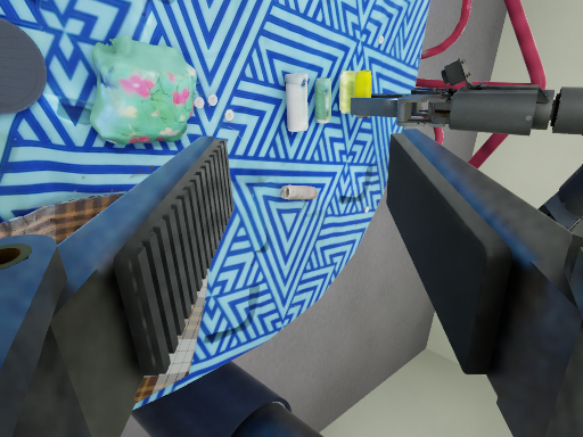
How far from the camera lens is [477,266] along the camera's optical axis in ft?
0.168

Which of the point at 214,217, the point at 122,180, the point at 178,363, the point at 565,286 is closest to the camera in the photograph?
the point at 565,286

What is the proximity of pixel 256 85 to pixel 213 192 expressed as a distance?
0.397 m

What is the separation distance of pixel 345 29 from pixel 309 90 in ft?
0.351

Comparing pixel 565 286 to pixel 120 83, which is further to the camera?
pixel 120 83

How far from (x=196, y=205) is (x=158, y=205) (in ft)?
0.039

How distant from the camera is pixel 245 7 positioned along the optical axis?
16.62 inches

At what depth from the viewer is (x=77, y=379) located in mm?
43

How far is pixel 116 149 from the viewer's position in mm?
359

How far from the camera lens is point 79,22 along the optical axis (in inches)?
12.29

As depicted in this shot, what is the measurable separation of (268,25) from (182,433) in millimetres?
578

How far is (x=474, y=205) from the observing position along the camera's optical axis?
0.197 ft

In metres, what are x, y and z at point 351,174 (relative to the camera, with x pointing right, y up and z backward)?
(0.097, 0.071, -0.656)

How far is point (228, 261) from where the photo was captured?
49.8 cm

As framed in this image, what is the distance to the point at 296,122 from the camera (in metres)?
0.494

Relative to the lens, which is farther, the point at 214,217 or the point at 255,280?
the point at 255,280

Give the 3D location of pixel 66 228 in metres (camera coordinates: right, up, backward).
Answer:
(-0.188, -0.008, -0.337)
